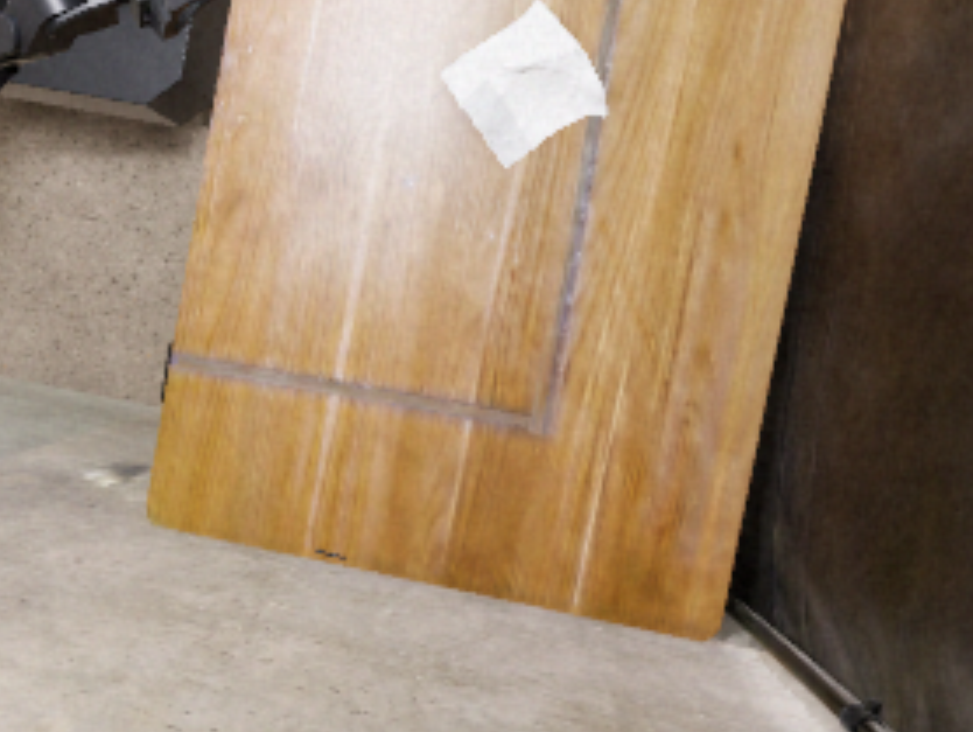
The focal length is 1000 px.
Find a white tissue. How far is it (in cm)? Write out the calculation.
Pixel: (498, 85)
Endpoints: (476, 123), (582, 49)
Size in the image = √((582 - 476)² + (123 - 49)²) = 129 px
Actual size ≈ 15.2 cm
Depth = focal length × actual size / size in the image = 1000 × 15.2 / 129 = 117.8 cm
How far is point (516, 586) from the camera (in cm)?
125.1
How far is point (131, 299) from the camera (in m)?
2.202
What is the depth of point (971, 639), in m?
0.730
